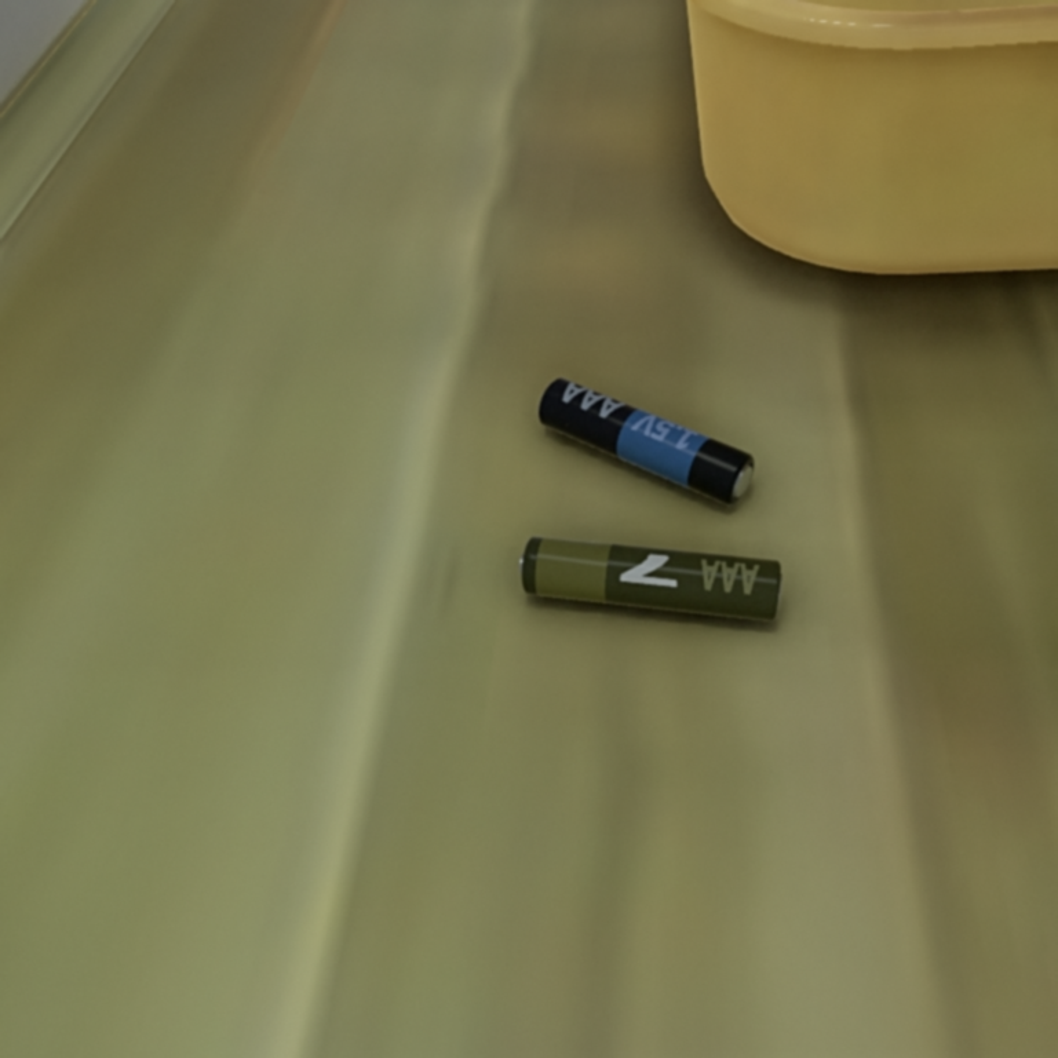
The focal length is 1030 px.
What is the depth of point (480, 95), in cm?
30.6
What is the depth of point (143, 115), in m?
0.320
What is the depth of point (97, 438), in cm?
22.4
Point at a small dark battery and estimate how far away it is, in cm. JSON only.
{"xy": [559, 569], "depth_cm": 17.6}
